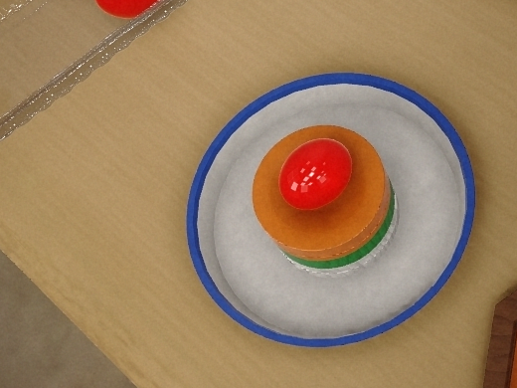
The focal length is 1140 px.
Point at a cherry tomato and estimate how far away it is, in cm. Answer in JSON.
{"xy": [311, 161], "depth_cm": 44.9}
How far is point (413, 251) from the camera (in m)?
0.48
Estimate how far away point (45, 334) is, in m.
1.36
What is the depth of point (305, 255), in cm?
46.3
